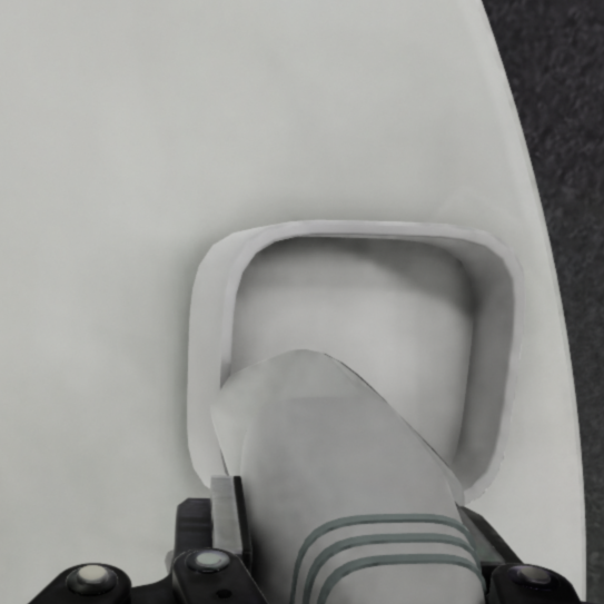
Tell me how far into the scene point <214, 423> sits, measured from the camera. Use a full sentence.
From where the picture was taken, point <214, 423> is about 19.8 cm away.
Compute the depth of point <564, 383> in camera coordinates. Use a full sentence.
Seen from the camera, point <564, 383> lies at a depth of 25.3 cm.
How far from the camera would you say point <62, 19> is? Use a full sentence.
Point <62, 19> has a depth from the camera of 21.2 cm.
Point <8, 230> or point <491, 487>: which one is farther away from the camera? Use a full sentence.
Seen from the camera, of point <8, 230> and point <491, 487> the further one is point <491, 487>.
What's the depth to point <129, 106>? Use a full sentence.
From where the picture was taken, point <129, 106> is about 21.8 cm away.
